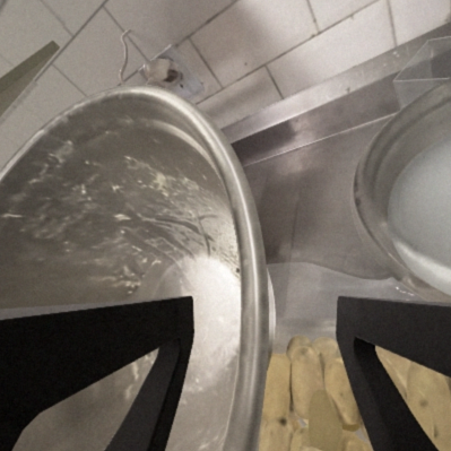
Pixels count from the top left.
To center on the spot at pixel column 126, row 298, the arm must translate left.
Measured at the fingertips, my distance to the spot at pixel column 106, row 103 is 0.157 m.
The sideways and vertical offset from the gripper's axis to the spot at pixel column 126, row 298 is 0.133 m to the left and 0.071 m down.
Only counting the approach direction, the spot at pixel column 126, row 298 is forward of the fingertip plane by 0.175 m.
